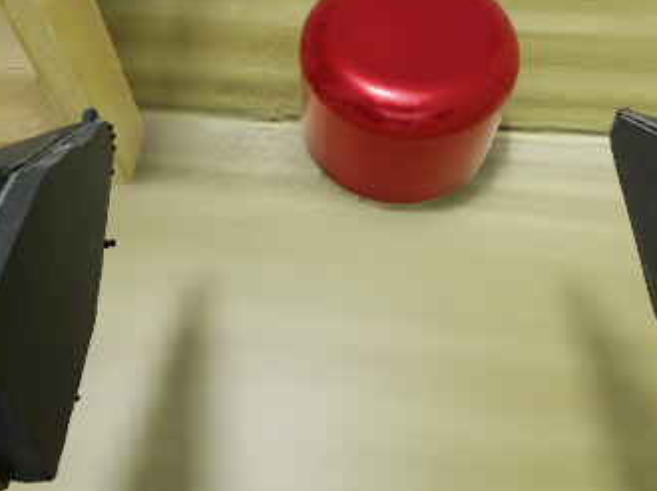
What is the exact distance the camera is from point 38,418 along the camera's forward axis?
7.2cm

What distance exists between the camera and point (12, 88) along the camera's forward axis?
15.6 centimetres

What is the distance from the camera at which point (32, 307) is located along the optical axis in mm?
70

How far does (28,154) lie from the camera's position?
81mm

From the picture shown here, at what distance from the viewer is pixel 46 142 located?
0.087 m

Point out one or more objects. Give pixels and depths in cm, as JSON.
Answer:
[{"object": "red cylinder", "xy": [381, 169], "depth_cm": 15.0}]

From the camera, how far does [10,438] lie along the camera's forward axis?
2.72 inches

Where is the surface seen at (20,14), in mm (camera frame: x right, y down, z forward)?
(-57, -43, 112)

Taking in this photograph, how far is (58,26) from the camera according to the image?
11.6 centimetres

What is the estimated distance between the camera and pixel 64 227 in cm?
8.0
